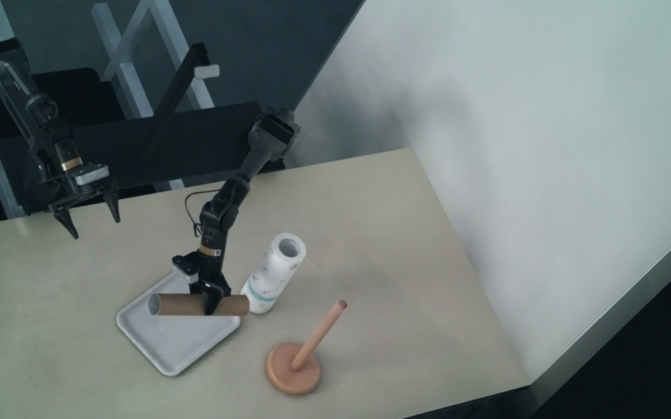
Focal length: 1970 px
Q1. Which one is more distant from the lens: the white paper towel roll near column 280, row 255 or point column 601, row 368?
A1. Point column 601, row 368 sits farther back.

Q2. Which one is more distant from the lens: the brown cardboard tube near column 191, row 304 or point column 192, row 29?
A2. Point column 192, row 29 sits farther back.

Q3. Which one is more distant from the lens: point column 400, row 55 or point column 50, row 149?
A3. Point column 400, row 55 sits farther back.

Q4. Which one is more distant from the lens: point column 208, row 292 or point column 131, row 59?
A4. Point column 131, row 59 sits farther back.

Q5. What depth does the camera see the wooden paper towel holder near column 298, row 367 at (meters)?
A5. I'd say 4.55 metres.

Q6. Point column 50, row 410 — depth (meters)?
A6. It's roughly 4.29 metres from the lens.

